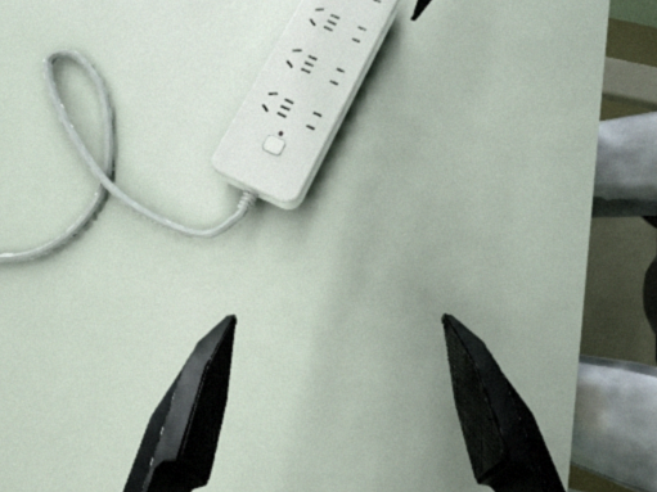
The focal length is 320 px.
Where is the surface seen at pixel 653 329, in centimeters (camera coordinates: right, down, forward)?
(28.0, 7.1, 28.2)

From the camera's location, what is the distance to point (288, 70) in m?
0.23

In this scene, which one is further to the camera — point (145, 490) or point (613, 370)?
point (613, 370)

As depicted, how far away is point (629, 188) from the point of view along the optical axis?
289 mm

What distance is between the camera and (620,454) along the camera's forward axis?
0.25 m

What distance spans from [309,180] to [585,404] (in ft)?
0.95

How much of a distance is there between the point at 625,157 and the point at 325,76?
0.28m

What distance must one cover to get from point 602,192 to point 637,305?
1.156ft

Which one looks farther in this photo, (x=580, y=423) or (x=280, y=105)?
(x=580, y=423)

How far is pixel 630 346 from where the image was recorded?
20.19 inches

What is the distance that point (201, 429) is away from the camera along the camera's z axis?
98 mm

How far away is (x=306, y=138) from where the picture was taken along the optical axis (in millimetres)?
228

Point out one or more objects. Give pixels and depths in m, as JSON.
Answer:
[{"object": "white power strip", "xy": [322, 82], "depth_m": 0.234}]

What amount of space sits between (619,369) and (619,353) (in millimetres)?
333

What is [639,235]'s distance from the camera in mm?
539

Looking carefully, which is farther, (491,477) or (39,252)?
(39,252)

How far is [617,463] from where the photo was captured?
24.8 cm

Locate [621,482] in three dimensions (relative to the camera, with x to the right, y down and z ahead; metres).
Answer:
(0.221, 0.178, 0.249)
